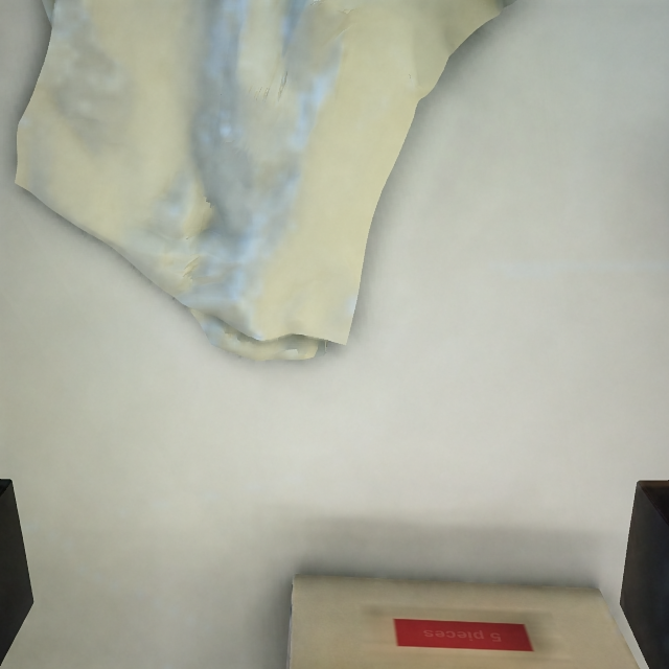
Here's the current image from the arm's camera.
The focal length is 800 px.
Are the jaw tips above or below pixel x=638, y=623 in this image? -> Above
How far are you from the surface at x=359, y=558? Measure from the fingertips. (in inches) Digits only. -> 8.7
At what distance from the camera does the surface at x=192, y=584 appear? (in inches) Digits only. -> 13.3
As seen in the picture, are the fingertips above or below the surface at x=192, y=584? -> Above
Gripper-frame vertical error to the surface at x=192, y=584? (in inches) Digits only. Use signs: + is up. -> -6.0
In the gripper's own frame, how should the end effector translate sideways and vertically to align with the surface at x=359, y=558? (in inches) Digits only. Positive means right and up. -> 0.5, -5.5
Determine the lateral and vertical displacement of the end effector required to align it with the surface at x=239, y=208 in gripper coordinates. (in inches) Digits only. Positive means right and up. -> -1.2, 0.5
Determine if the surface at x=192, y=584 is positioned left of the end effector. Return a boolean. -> True
